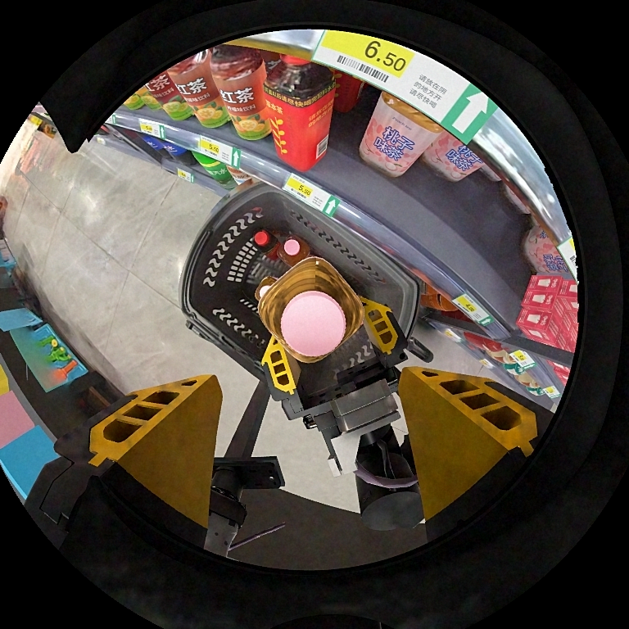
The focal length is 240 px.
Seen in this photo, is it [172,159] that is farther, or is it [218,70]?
[172,159]

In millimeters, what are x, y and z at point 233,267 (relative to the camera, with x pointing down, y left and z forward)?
(-138, 238, 666)

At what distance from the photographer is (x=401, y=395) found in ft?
0.311

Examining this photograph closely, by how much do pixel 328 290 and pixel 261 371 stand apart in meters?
0.353

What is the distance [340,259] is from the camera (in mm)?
635

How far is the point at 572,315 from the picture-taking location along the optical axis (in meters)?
0.278

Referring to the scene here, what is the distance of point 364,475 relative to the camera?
0.143 metres

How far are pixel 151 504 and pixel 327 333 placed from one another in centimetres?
12.0

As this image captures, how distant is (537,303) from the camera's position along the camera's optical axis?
325 millimetres

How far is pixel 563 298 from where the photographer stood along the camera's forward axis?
0.269 meters

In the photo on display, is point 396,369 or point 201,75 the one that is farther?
point 396,369

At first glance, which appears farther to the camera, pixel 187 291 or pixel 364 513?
pixel 187 291

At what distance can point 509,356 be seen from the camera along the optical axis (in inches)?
25.86

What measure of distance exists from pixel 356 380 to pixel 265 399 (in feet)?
1.921

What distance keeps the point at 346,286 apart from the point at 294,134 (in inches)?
7.89

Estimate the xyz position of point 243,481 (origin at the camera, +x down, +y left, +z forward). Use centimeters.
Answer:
(32.7, 13.9, 37.8)

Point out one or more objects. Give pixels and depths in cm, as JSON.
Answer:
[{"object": "red herbal tea bottle", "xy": [291, 92], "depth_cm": 15.8}]

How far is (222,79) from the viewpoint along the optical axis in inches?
6.51
